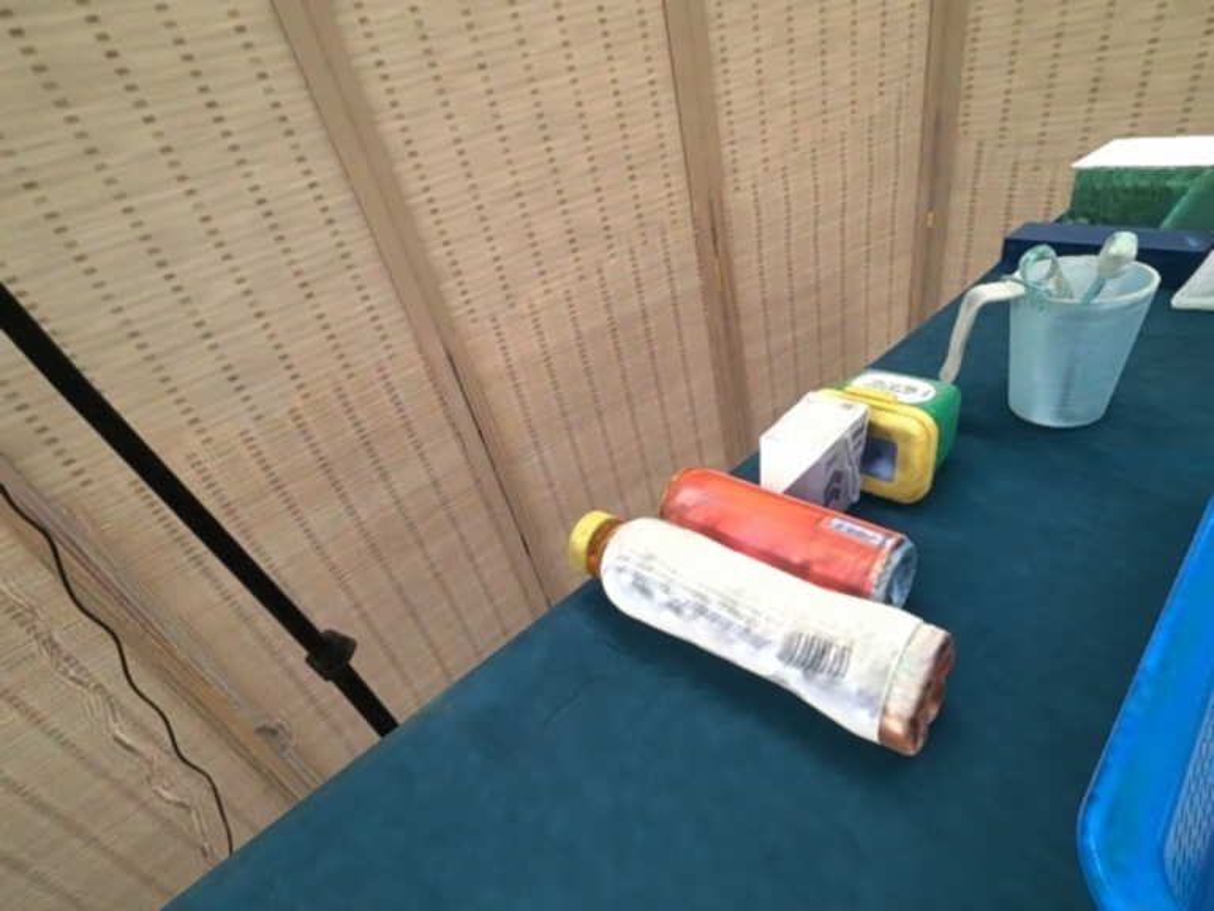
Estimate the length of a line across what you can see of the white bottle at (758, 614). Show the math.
True span ~ 20.3 cm
Edges: (593, 534), (940, 702)
Apparent span = sqrt((940 - 593)**2 + (702 - 534)**2) = 386 px
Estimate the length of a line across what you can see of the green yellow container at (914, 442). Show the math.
True span ~ 9.3 cm
Edges: (870, 493), (894, 373)
Apparent span = sqrt((894 - 870)**2 + (493 - 373)**2) = 122 px
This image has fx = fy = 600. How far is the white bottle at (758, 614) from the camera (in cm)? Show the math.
Depth = focal length * true span / apparent span = 600 * 20.3 / 386 = 31.6 cm
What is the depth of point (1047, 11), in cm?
97.1
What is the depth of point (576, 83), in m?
0.846
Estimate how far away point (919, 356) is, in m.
0.567
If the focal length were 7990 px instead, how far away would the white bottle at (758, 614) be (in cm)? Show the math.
Depth = focal length * true span / apparent span = 7990 * 20.3 / 386 = 420.2 cm
